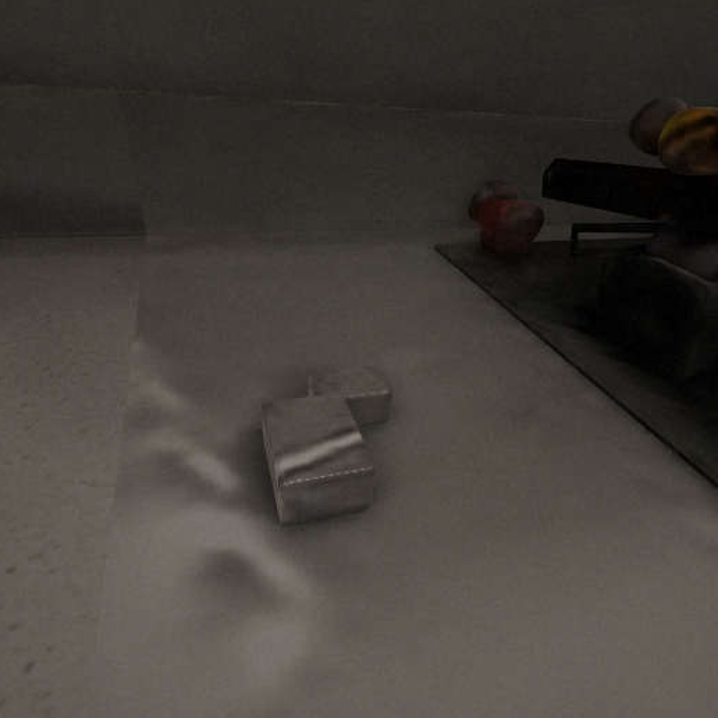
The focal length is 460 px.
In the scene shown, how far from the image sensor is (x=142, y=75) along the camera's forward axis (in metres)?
0.35

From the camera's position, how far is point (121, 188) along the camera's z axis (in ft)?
1.22

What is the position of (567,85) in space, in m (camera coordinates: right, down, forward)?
(0.199, -0.259, 0.452)

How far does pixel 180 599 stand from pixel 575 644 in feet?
0.41

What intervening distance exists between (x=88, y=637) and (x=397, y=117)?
1.366 ft

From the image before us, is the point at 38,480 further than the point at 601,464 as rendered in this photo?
No

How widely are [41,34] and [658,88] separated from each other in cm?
54.7

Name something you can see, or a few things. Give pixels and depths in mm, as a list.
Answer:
- small grey block (342, 476): 158 mm

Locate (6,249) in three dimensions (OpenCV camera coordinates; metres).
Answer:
(-0.261, -0.080, 0.346)

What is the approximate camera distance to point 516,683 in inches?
4.99

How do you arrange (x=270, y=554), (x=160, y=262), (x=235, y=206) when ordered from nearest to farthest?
(x=270, y=554), (x=160, y=262), (x=235, y=206)

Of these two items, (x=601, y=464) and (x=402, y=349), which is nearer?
(x=601, y=464)

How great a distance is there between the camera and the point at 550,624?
0.14 m

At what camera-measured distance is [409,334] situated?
290 mm

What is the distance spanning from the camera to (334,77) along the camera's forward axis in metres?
0.39

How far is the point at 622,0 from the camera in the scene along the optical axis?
42.6 centimetres

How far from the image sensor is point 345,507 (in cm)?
16.8

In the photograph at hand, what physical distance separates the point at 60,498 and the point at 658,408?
0.28 meters
